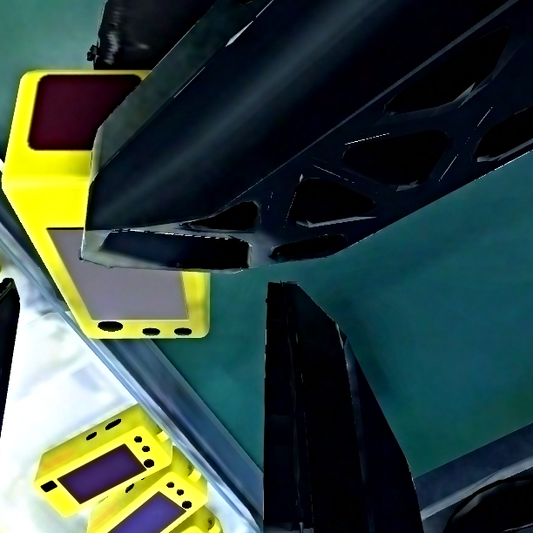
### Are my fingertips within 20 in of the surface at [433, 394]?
yep

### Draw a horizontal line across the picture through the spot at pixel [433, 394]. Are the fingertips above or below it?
above

